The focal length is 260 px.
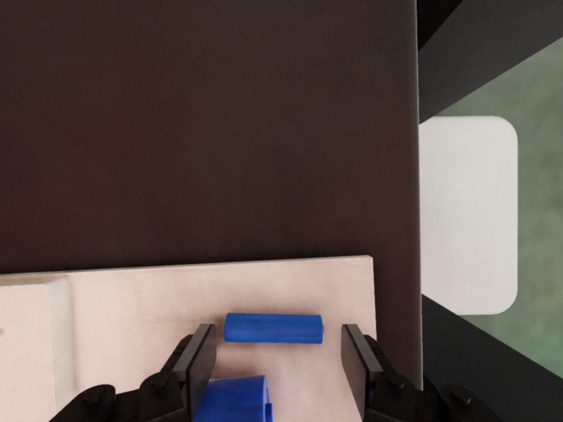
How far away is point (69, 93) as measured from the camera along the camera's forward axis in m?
0.150

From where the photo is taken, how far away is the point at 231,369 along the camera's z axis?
0.144 meters

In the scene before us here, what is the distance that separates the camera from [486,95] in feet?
2.894

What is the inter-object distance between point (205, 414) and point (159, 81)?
17.2 centimetres

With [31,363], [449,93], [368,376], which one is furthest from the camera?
[449,93]

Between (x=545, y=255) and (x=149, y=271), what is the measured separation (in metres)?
1.217

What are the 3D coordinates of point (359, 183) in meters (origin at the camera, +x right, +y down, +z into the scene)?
(0.047, -0.017, 0.158)

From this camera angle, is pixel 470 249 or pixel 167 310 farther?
pixel 470 249

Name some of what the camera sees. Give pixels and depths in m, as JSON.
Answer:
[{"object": "thin blue cylinder", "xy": [309, 324], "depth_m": 0.132}]

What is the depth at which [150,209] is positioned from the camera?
15.2cm

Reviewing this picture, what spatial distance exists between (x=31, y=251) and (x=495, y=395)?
41.0 cm

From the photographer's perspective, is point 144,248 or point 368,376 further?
point 144,248

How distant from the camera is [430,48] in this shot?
0.281 m

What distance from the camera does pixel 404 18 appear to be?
0.155 metres

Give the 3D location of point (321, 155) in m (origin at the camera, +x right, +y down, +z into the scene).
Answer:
(0.024, -0.033, 0.156)

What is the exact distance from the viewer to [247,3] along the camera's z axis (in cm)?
15.2

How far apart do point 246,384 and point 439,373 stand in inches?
11.22

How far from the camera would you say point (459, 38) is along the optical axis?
0.266 metres
